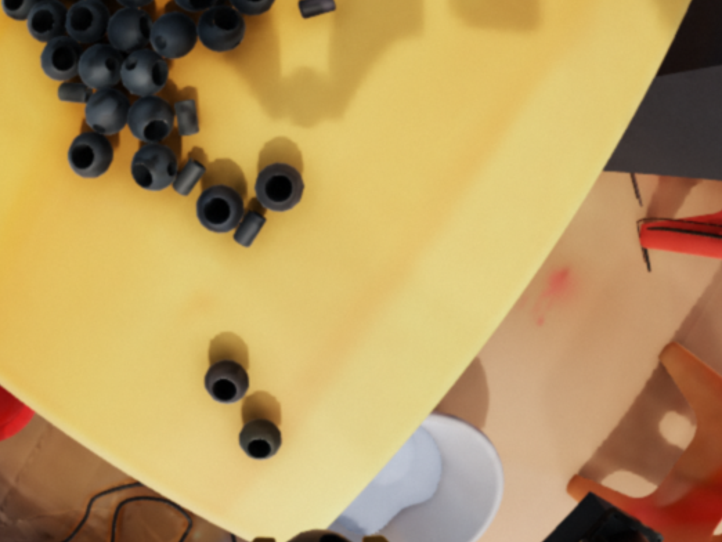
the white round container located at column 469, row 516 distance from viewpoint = 69.4 cm
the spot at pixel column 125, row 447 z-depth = 20.3 cm
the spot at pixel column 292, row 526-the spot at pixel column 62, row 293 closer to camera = the spot at pixel column 62, row 293
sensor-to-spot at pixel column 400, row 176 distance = 19.3 cm
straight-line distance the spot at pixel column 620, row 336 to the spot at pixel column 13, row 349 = 86.4 cm
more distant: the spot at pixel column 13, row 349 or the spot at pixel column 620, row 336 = the spot at pixel column 620, row 336
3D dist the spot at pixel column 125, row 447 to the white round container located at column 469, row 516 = 63.1 cm
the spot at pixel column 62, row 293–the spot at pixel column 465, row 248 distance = 16.8 cm
